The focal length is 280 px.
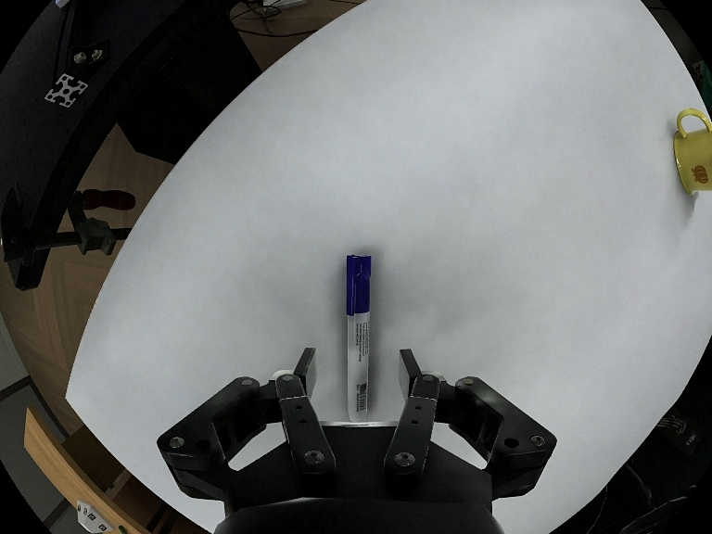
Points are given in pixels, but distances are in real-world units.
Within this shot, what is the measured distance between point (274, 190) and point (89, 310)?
59.70 inches

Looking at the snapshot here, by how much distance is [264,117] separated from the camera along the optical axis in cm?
17.8

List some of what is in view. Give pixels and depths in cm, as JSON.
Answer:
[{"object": "white marker", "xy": [355, 398], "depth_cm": 19.1}]

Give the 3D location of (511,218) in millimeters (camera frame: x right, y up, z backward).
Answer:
(119, 37, -189)

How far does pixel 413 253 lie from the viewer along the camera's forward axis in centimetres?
19.2

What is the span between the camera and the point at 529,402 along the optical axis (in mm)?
212

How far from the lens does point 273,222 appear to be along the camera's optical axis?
189 millimetres

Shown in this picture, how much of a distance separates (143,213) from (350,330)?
198 millimetres

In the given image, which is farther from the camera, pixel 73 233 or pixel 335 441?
pixel 73 233

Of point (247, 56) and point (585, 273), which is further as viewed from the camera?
point (247, 56)

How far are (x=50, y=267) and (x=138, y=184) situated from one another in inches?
36.62

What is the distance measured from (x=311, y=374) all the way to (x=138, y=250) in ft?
0.608

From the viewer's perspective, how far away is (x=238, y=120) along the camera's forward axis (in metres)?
0.178

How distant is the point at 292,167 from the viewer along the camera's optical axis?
7.24 inches

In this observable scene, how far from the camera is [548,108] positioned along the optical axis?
176mm

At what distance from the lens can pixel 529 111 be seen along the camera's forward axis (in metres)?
0.177

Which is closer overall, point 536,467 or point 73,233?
point 536,467

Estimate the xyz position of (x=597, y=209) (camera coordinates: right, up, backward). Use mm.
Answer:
(225, 54, -187)
